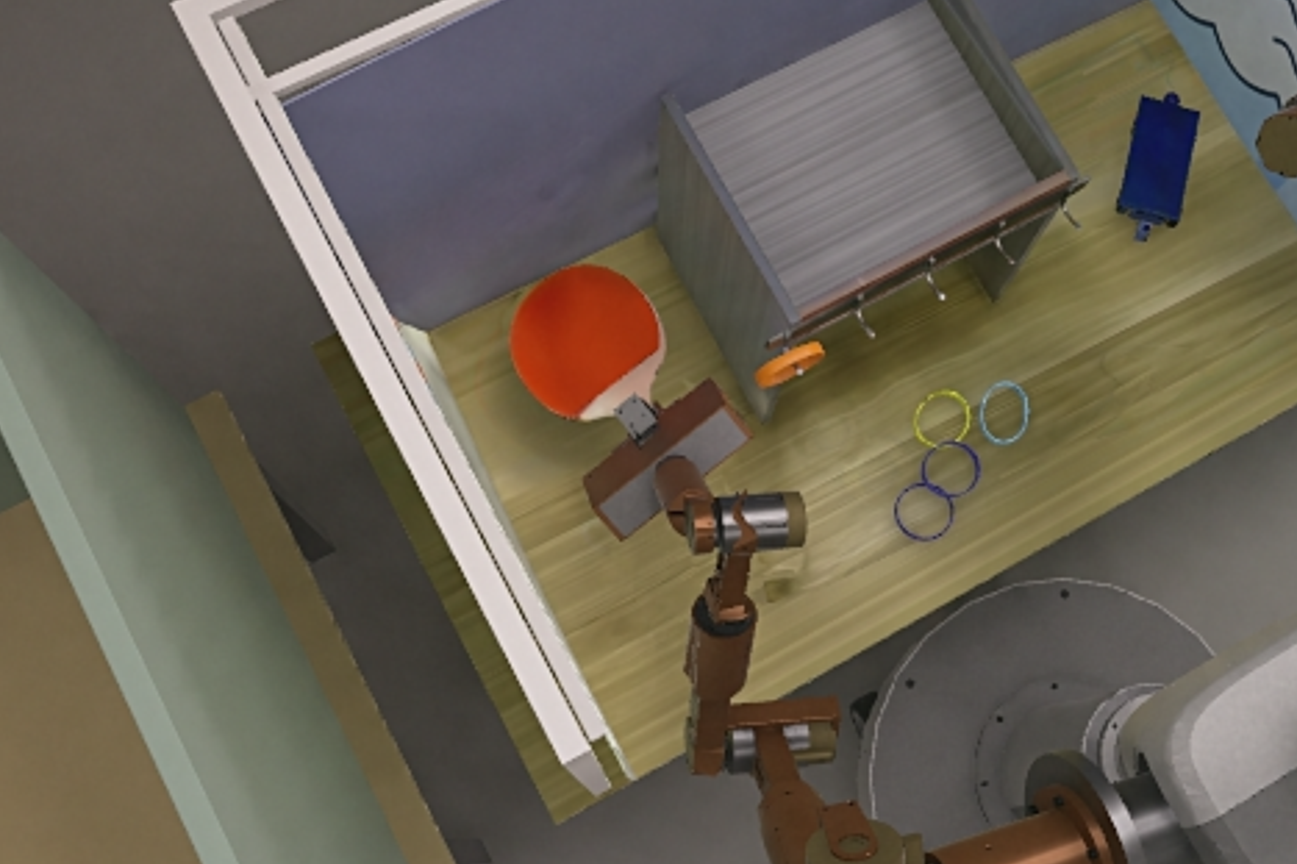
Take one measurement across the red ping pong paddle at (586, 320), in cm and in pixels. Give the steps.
Real size ~ 16.3 cm
Edge pixels: (584, 264), (590, 419)
Apparent size = sqrt((590 - 584)**2 + (419 - 264)**2) = 155 px
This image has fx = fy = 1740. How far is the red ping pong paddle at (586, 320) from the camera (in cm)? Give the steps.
Distance = focal length * real size / apparent size = 1740 * 16.3 / 155 = 183.0 cm
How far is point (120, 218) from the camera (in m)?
2.734
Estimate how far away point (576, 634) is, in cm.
190.4
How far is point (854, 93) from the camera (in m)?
1.762
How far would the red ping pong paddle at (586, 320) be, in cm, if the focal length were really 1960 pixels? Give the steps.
Distance = focal length * real size / apparent size = 1960 * 16.3 / 155 = 206.1 cm
